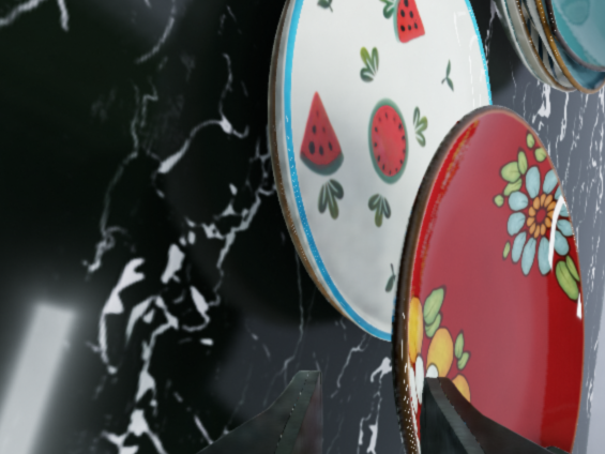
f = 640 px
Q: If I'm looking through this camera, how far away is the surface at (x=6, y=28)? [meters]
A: 0.195 meters
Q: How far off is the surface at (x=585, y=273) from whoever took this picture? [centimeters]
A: 66.2 centimeters
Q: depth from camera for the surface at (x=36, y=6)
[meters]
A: 0.202 meters
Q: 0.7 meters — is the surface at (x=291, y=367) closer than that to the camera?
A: yep
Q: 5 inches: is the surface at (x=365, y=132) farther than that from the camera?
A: yep
